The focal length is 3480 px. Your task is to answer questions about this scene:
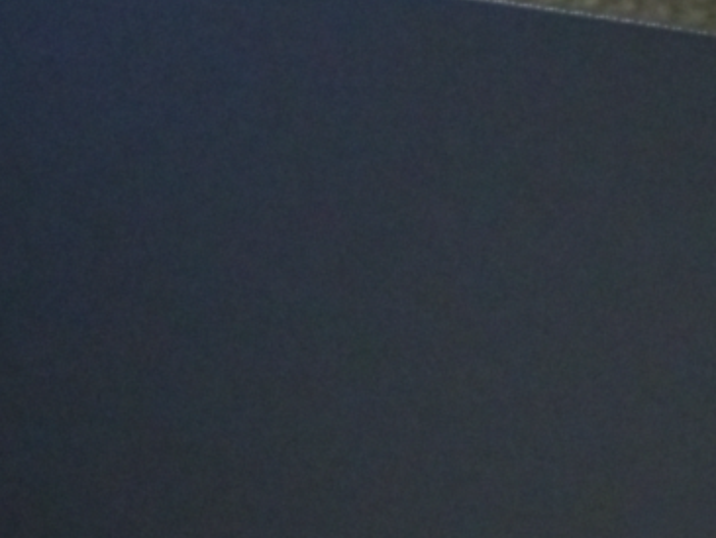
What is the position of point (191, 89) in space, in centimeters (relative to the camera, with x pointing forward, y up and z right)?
(82.7, 4.3, -4.0)

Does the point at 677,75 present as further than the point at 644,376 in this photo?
Yes

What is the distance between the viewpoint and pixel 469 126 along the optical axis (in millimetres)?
820

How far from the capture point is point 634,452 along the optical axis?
0.73 m

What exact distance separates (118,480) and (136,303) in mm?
57

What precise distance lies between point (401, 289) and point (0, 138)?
10.6cm

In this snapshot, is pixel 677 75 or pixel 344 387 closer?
pixel 344 387

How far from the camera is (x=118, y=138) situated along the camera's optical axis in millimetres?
811

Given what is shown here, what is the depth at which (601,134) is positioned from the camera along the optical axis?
2.689ft

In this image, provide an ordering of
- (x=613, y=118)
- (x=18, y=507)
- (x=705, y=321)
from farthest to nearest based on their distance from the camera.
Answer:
1. (x=613, y=118)
2. (x=705, y=321)
3. (x=18, y=507)

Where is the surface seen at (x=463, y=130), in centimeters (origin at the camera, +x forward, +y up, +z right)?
(81.9, 3.3, 2.5)

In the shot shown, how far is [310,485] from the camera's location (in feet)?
2.37

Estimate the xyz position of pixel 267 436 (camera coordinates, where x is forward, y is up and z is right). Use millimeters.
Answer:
(732, -35, -19)

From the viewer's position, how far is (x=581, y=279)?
30.59 inches

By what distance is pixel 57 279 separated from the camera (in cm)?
77.0

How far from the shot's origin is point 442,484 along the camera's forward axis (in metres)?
0.72

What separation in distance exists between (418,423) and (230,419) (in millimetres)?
40

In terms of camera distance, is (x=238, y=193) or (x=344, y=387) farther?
(x=238, y=193)

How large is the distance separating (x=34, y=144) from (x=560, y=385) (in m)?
0.14

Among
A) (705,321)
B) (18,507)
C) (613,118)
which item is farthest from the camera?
(613,118)

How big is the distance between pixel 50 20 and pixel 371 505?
0.612 ft

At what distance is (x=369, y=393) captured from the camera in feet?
2.44

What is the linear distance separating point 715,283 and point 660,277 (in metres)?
0.01
